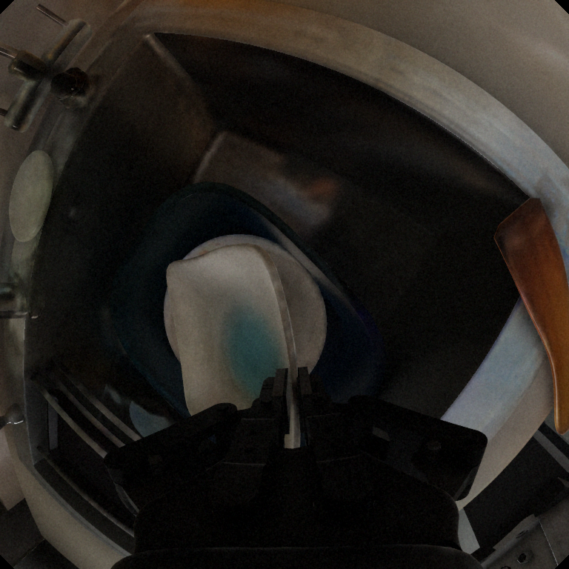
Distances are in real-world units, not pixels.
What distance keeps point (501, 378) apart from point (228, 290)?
8.36 inches

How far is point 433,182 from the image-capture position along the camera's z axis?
0.20 metres

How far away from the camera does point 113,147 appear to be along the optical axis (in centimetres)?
21.0

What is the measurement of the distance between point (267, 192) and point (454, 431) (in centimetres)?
33.3

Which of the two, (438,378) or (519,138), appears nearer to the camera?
(519,138)

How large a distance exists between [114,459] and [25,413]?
1.235 feet

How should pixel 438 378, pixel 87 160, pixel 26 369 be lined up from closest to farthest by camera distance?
pixel 438 378, pixel 87 160, pixel 26 369

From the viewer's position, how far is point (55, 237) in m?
0.20

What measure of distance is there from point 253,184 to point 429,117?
0.26 metres

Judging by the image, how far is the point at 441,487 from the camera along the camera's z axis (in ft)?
0.17

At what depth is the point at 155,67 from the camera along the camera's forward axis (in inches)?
7.30

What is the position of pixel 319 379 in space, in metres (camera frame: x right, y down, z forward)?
(0.019, 0.051, 0.137)

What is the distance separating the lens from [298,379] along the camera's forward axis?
0.429ft

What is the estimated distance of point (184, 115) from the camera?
0.27 meters

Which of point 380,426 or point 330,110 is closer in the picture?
point 380,426

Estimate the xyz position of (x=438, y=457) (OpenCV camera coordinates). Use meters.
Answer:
(0.049, 0.056, 0.065)

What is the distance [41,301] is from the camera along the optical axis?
0.692 ft
